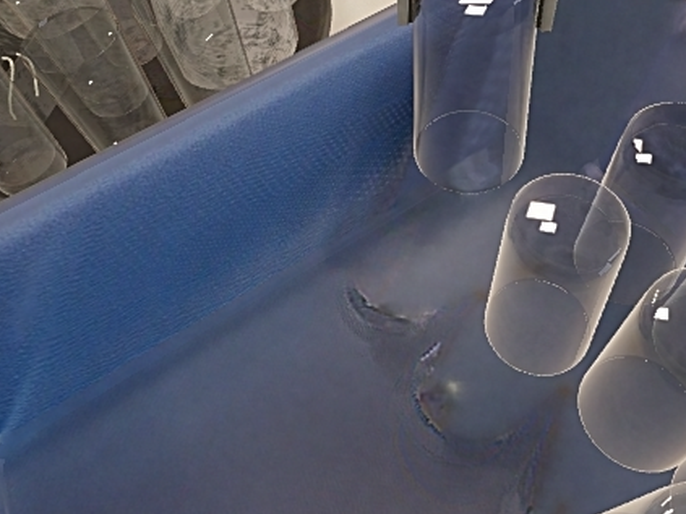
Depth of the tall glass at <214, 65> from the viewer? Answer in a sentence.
The tall glass at <214, 65> appears at a camera distance of 400 millimeters.
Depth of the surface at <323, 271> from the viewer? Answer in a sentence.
The surface at <323, 271> appears at a camera distance of 406 millimeters.
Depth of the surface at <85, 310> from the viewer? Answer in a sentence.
The surface at <85, 310> appears at a camera distance of 346 millimeters.
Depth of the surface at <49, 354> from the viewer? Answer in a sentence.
The surface at <49, 354> appears at a camera distance of 354 millimeters.
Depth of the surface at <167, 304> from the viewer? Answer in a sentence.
The surface at <167, 304> appears at a camera distance of 373 millimeters.
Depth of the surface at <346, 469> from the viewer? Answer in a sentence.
The surface at <346, 469> appears at a camera distance of 344 millimeters.
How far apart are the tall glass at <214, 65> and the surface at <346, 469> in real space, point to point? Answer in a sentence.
In the real scene, the tall glass at <214, 65> and the surface at <346, 469> are separated by 269 millimeters, point to point.
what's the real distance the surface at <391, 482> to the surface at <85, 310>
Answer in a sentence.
The straight-line distance between the surface at <391, 482> and the surface at <85, 310> is 193 millimeters.
